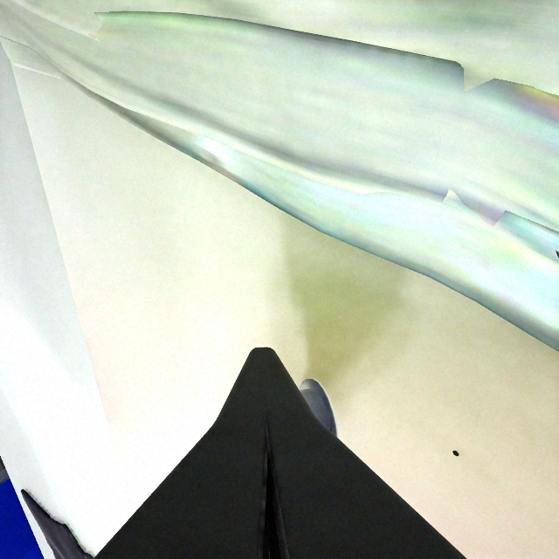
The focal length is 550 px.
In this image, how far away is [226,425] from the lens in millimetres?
78

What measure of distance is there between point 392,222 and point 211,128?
33 mm

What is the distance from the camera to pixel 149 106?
98 mm

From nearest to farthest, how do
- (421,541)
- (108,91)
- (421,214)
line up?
(421,541) < (421,214) < (108,91)

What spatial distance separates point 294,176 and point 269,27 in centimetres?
2.1

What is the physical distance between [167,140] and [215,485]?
0.066 m

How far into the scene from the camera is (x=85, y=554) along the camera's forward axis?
377mm

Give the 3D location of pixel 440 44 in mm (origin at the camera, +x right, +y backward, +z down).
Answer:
(19, -64, -27)

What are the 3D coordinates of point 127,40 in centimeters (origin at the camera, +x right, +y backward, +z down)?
(-2.5, -9.1, -3.9)

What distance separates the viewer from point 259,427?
0.255ft

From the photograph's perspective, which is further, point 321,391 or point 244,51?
point 321,391

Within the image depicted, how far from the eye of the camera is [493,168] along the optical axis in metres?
0.068

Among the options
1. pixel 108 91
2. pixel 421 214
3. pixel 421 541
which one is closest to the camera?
pixel 421 541

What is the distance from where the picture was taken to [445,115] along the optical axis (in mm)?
68

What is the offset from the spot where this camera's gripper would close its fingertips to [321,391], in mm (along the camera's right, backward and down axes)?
(12, 7, 3)

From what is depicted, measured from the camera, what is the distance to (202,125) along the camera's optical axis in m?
0.089

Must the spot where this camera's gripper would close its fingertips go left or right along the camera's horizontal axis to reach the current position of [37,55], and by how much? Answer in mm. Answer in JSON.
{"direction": "left", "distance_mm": 56}

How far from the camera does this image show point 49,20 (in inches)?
4.32

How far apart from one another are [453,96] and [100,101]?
0.082m

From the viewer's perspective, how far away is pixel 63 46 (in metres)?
0.112

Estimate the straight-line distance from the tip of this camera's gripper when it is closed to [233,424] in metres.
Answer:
0.039

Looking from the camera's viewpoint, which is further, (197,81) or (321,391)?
(321,391)

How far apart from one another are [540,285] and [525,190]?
1.3 cm

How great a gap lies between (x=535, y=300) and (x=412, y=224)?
1.9 centimetres

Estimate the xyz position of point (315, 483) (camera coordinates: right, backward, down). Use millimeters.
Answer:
(4, -64, 24)

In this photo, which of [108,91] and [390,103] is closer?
[390,103]
